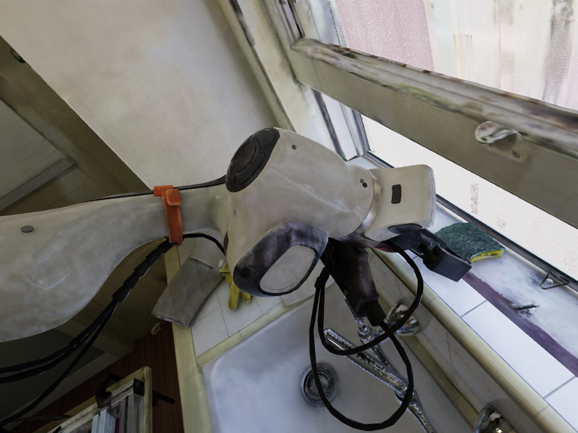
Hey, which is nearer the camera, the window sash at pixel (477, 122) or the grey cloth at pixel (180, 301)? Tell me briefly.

It's the window sash.

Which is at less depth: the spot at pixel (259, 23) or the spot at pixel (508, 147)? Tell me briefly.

The closer one is the spot at pixel (508, 147).

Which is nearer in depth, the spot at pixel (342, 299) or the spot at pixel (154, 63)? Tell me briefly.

That would be the spot at pixel (154, 63).

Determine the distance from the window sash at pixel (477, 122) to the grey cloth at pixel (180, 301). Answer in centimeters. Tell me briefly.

93.7 centimeters or so.

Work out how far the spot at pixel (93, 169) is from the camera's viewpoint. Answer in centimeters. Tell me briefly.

The camera is 152.1 centimeters from the spot at pixel (93, 169).

